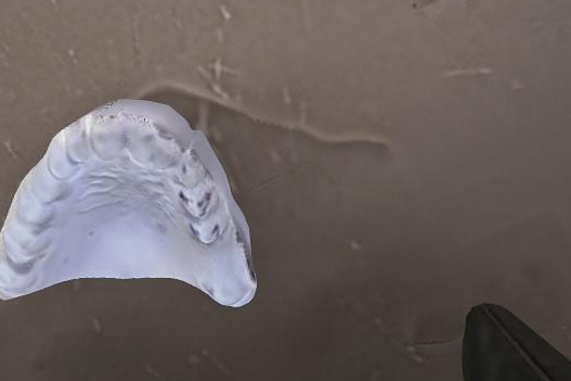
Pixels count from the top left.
After a 80 millimeters push forward along its pointing axis, is the end effector still shy of the lavender dental model? Answer yes or no. Answer: No.
if the hand moves 20 millimeters straight ahead, does it still fall short of point (561, 241)
Answer yes or no. Answer: Yes.
Sideways move to line up with the lavender dental model, please. [millimetres] Positive means right. Answer: -25
hmm, point (561, 241)... left of my hand or right? Answer: right
